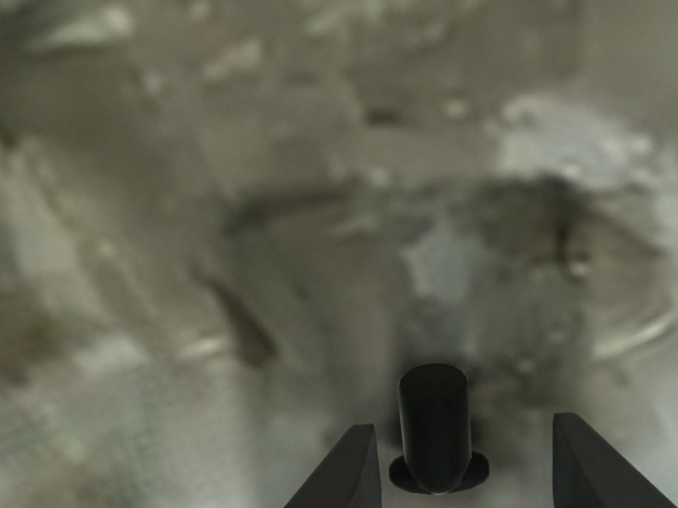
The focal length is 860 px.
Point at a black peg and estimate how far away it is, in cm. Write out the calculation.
Position in the image: (435, 437)
Opposite edges: (436, 494), (450, 365)
Span in pixels = √((450 - 436)² + (494 - 365)²) = 130 px
Real span ≈ 1.7 cm
Distance from the camera = focal length × real span / span in pixels = 860 × 1.7 / 130 = 11.2 cm
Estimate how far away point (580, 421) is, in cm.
10.6
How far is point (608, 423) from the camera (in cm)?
12.1
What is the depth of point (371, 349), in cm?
11.6
